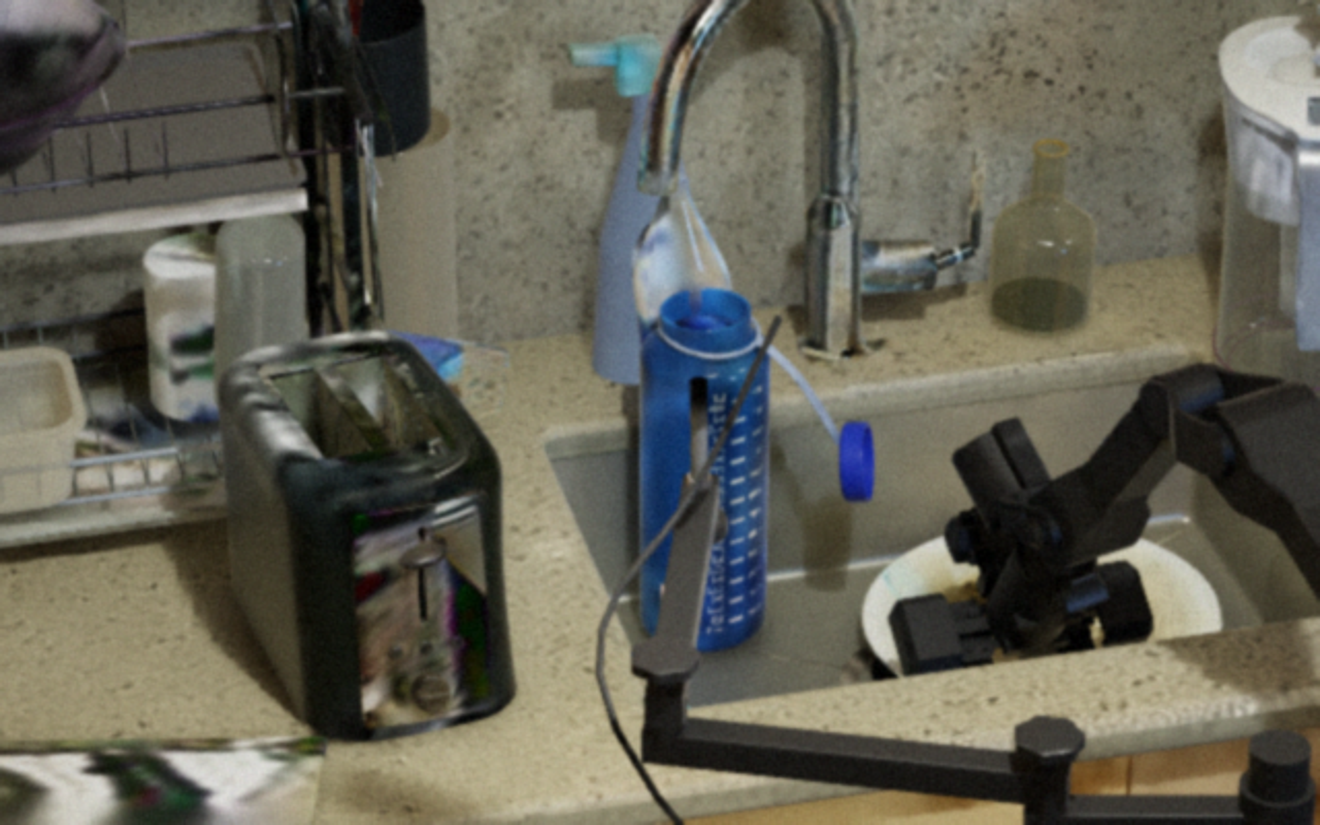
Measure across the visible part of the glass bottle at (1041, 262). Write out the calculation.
Real size ≈ 15.4 cm
Edges: (1036, 335), (1051, 138)
Apparent size = √((1051 − 1036)² + (335 − 138)²) = 198 px
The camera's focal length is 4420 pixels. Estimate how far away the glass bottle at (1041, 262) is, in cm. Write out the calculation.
Distance from the camera = focal length × real size ÷ apparent size = 4420 × 15.4 ÷ 198 = 343.8 cm
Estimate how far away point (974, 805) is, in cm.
300.7
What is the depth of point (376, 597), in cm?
290.1
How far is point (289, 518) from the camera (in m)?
2.89
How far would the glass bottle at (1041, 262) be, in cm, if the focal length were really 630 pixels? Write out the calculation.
Distance from the camera = focal length × real size ÷ apparent size = 630 × 15.4 ÷ 198 = 49.0 cm
